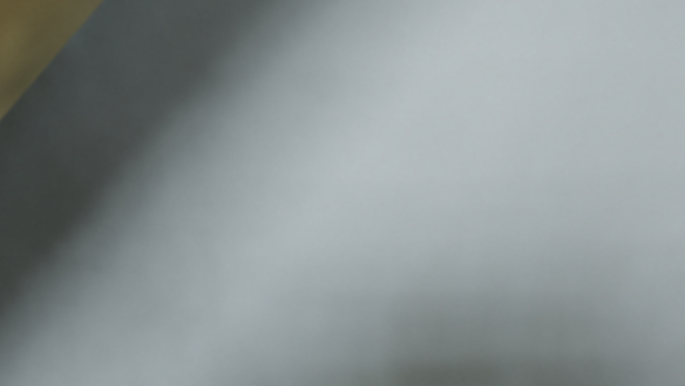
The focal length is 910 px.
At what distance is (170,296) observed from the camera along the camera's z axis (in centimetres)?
18.1

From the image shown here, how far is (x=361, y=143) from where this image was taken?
0.611 ft

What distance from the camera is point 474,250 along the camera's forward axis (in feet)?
0.604

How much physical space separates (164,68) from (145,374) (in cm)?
6.2

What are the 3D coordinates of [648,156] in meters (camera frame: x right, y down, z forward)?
(0.063, -0.008, 0.188)

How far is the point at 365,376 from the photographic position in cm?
18.1

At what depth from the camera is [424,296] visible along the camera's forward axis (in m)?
0.183

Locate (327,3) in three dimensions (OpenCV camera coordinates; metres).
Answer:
(-0.003, -0.040, 0.190)

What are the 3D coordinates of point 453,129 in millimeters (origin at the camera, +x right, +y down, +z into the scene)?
(23, -13, 187)

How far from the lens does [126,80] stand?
0.611 ft

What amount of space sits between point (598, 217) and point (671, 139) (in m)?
0.023

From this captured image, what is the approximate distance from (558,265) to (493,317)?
17 mm

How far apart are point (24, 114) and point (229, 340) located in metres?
0.062

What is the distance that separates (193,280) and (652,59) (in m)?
0.105

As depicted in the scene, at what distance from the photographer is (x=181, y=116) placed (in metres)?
0.186

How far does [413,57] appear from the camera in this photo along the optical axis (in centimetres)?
18.9

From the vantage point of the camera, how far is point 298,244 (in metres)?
0.183
